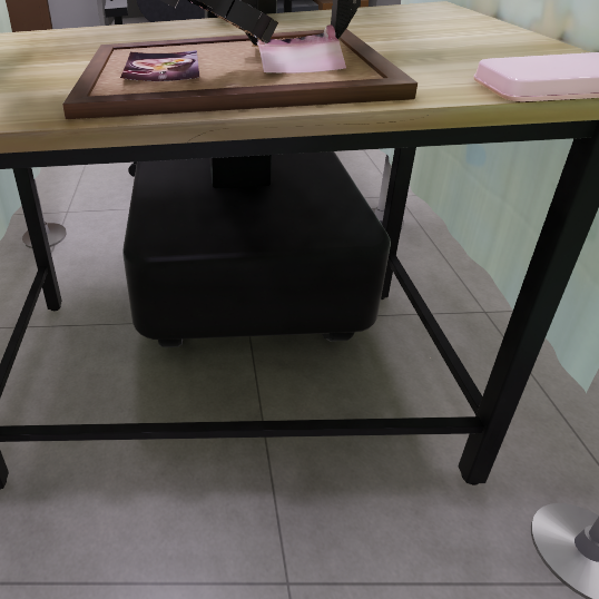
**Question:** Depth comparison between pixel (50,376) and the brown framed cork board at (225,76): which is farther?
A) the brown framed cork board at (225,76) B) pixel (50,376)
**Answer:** B

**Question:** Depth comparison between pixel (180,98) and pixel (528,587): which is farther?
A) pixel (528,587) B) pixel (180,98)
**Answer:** A

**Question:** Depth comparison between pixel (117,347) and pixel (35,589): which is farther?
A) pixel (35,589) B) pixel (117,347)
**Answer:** B

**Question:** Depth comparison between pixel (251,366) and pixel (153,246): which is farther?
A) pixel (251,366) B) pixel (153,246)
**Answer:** A

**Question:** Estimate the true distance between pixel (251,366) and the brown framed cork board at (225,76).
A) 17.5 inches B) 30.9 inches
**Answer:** B

